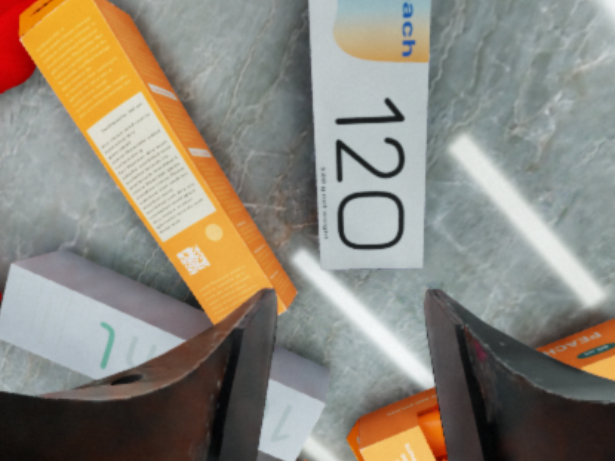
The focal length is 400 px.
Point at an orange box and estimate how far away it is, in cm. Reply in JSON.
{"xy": [187, 209], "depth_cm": 18.3}
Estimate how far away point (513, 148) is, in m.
0.20
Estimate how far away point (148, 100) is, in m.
0.17
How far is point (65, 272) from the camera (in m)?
0.20
